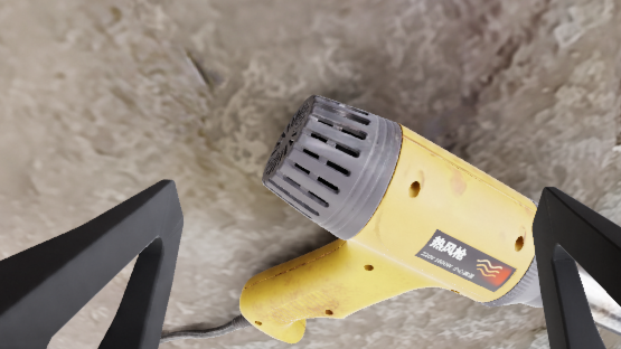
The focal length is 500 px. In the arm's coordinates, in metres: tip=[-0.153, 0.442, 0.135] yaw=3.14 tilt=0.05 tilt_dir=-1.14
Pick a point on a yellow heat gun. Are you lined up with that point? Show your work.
Yellow heat gun: pixel (395, 223)
Where the gripper would land: (364, 35)
Offset right in the picture ≈ 0.015 m
Offset up in the picture ≈ -0.059 m
Picture right, in the arm's axes = (cos(yaw), sin(yaw)) = (cos(3.14), sin(3.14)) = (-1.000, 0.002)
Picture up, in the arm's axes = (-sin(yaw), cos(yaw)) = (-0.002, -1.000)
Move = offset right * picture right + offset up * picture up = 0.015 * (-1.000, 0.002) + (-0.059) * (-0.002, -1.000) = (-0.015, 0.059) m
New position = tip + move = (-0.153, 0.442) + (-0.015, 0.059) = (-0.168, 0.501) m
Length of the move = sqrt((-0.015)^2 + 0.059^2) = 0.061 m
Lined up (within 0.02 m)? 0.061 >= 0.02, so no
